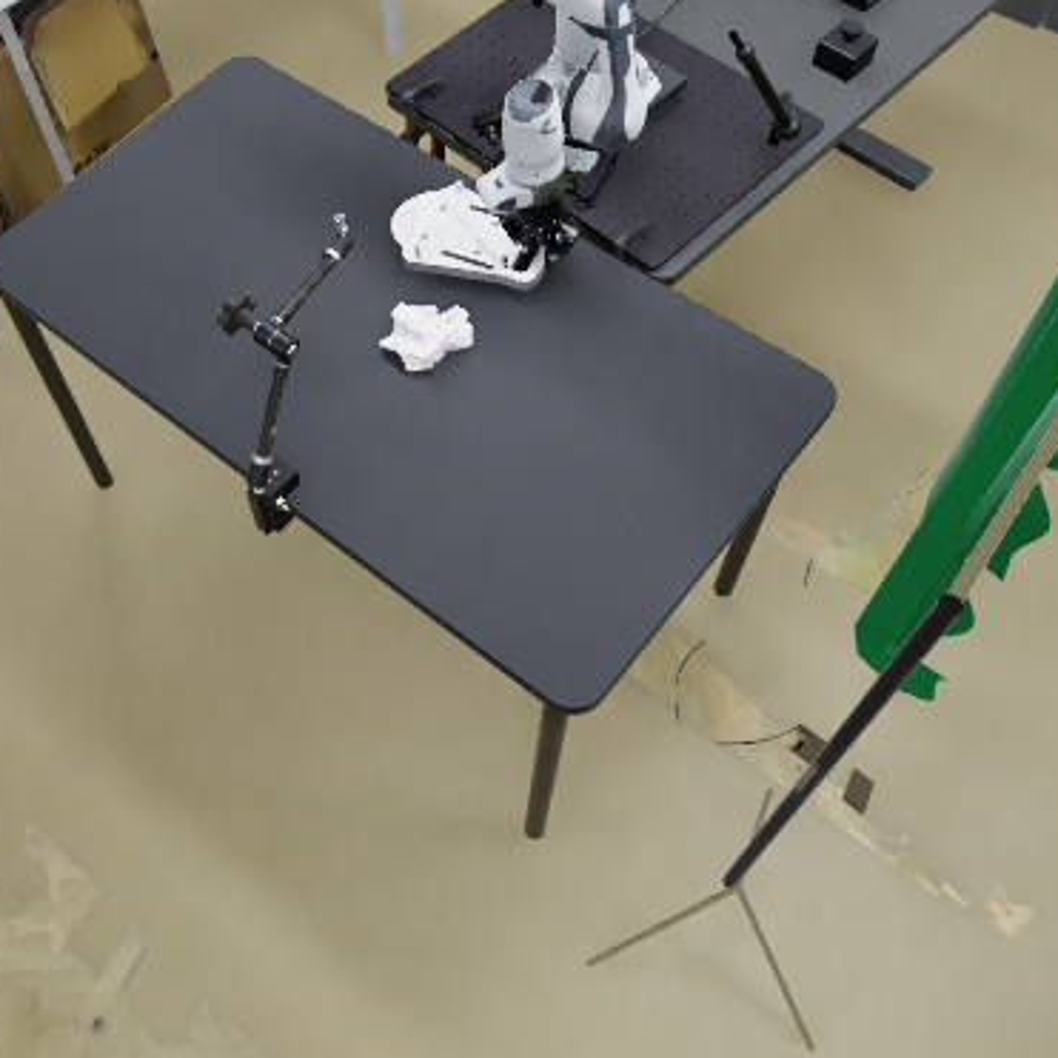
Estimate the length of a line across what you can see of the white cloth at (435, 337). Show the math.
True size ~ 13.1 cm
Edges: (390, 335), (472, 340)
Size in the image = sqrt((472 - 390)**2 + (340 - 335)**2) = 82 px
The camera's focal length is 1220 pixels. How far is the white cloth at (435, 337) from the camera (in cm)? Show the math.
Depth = focal length * true size / size in the image = 1220 * 13.1 / 82 = 194.9 cm
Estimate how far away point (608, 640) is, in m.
1.671
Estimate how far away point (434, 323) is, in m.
1.934
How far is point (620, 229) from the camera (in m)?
2.064
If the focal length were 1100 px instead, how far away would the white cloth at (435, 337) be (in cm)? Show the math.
Depth = focal length * true size / size in the image = 1100 * 13.1 / 82 = 175.7 cm
